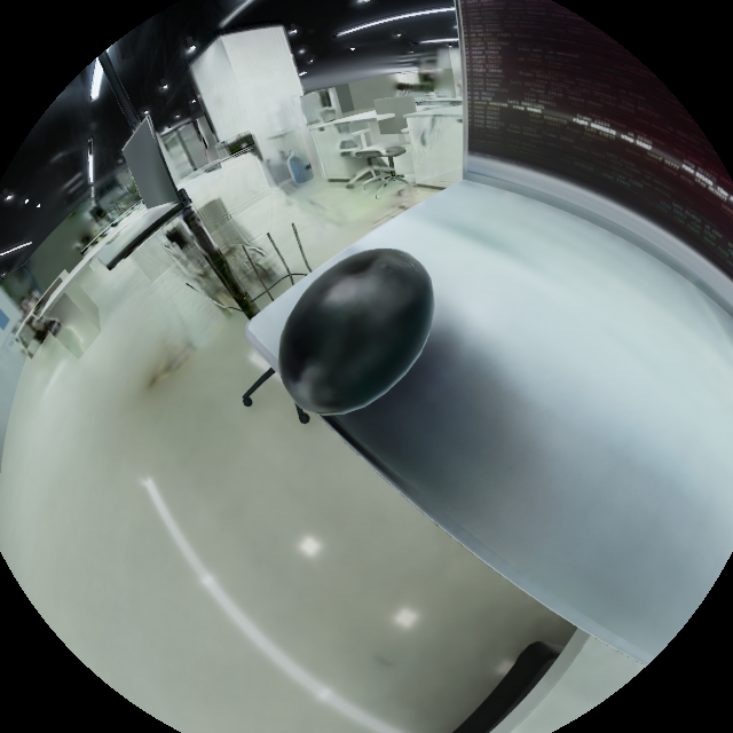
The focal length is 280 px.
Prompt: Measure how much further back the surface at (495,125) is relative to the surface at (464,438).
1. 11.8 centimeters
2. 5.9 centimeters
Response: 2. 5.9 centimeters

Prompt: the black mouse at (392,320) further from lens than the surface at (418,258)
1. Yes
2. No
Response: 2. No

Prompt: Depth estimate for the surface at (474,269), please.
1. 13.4 centimeters
2. 7.9 centimeters
3. 2.7 centimeters
4. 4.7 centimeters
Response: 1. 13.4 centimeters

Prompt: What's the camera's distance to the surface at (331,281)?
1. 5.3 centimeters
2. 9.7 centimeters
3. 2.9 centimeters
4. 1.6 centimeters
Response: 2. 9.7 centimeters

